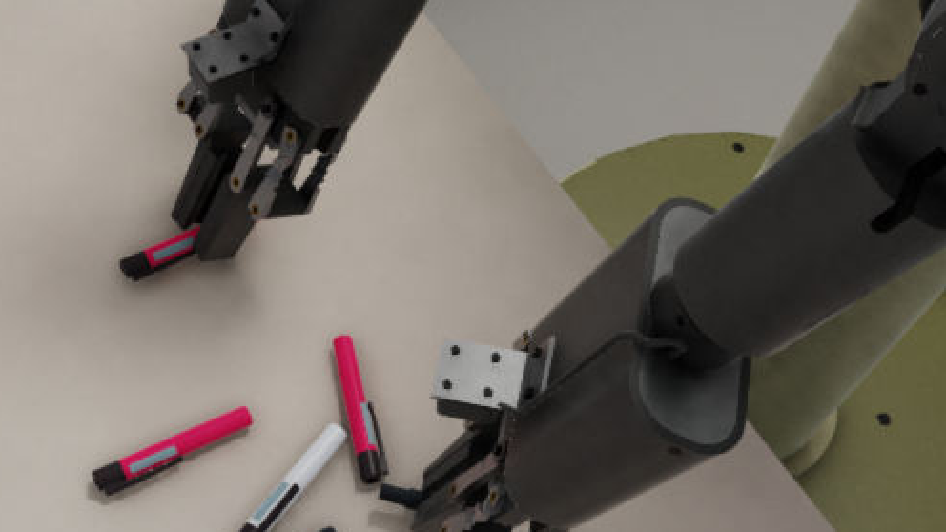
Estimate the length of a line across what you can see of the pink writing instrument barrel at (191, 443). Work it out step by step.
Actual size: about 8.2 cm
Endpoints: (95, 485), (251, 418)
Size in pixels = sqrt((251 - 95)^2 + (485 - 418)^2) = 170 px
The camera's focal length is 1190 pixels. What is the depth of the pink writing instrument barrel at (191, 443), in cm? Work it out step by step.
Distance = focal length * actual size / size in pixels = 1190 * 8.2 / 170 = 57.4 cm
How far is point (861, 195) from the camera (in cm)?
30.6
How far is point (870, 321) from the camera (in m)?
0.84
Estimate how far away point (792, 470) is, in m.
1.05
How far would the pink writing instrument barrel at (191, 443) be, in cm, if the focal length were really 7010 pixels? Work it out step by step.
Distance = focal length * actual size / size in pixels = 7010 * 8.2 / 170 = 338.1 cm
